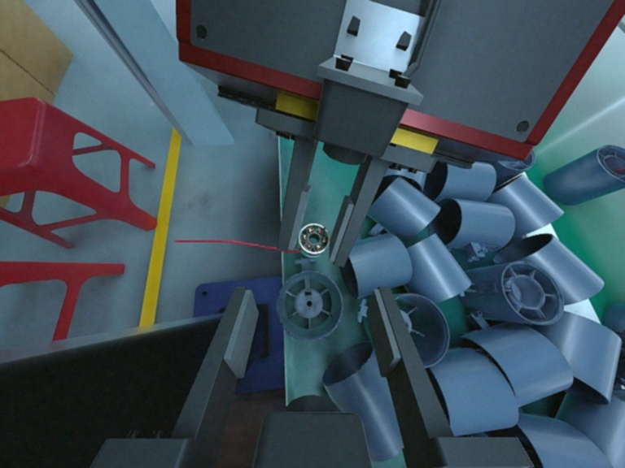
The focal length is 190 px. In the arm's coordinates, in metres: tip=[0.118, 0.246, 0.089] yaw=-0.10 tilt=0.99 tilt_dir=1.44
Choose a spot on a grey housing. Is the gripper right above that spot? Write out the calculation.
Grey housing: pixel (303, 309)
Going straight down, the gripper lands at: (308, 300)
Gap right in the image ≈ -0.005 m
Gap up in the image ≈ -0.009 m
Image right, in the arm's axes = (cos(yaw), sin(yaw)) = (cos(-0.10), sin(-0.10)) = (0.995, -0.100)
Image up, in the arm's axes = (-sin(yaw), cos(yaw)) = (0.100, 0.995)
Move = gap right · image right + gap up · image up = -0.005 · (0.995, -0.100) + (-0.009) · (0.100, 0.995) = (-0.006, -0.008) m
Goal = tip + move = (0.118, 0.246) + (-0.006, -0.008) = (0.112, 0.238) m
Length of the move = √((-0.006)² + (-0.008)²) = 0.010 m
Lined up (within 0.02 m)? 0.010 < 0.02, so yes
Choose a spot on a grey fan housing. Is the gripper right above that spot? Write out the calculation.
Grey fan housing: pixel (489, 225)
Going straight down, the gripper lands at: (308, 300)
Gap right in the image ≈ 0.173 m
Gap up in the image ≈ 0.069 m
Image right, in the arm's axes = (cos(yaw), sin(yaw)) = (cos(-0.10), sin(-0.10)) = (0.995, -0.100)
Image up, in the arm's axes = (-sin(yaw), cos(yaw)) = (0.100, 0.995)
Move = gap right · image right + gap up · image up = 0.173 · (0.995, -0.100) + 0.069 · (0.100, 0.995) = (0.179, 0.051) m
Goal = tip + move = (0.118, 0.246) + (0.179, 0.051) = (0.297, 0.297) m
Length of the move = √(0.179² + 0.051²) = 0.186 m
Lined up (within 0.02 m)? 0.186 ≥ 0.02, so no
